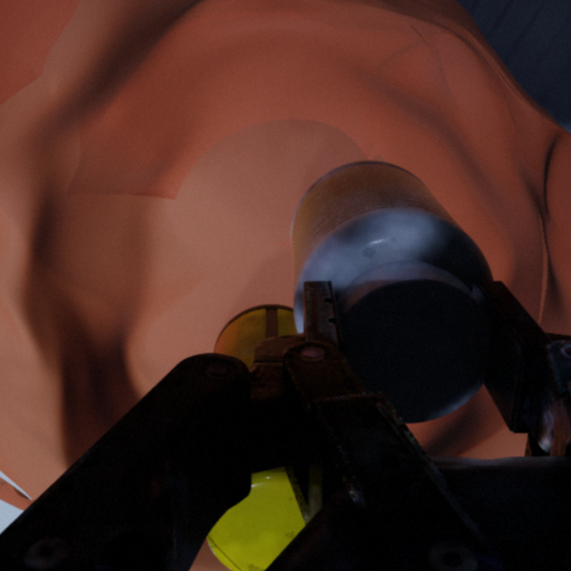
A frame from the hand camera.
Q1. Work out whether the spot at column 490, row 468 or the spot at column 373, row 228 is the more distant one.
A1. the spot at column 373, row 228

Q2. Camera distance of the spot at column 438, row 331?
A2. about 15.3 cm

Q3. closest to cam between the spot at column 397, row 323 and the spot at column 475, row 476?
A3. the spot at column 475, row 476

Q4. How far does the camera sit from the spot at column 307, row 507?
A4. about 11.5 cm

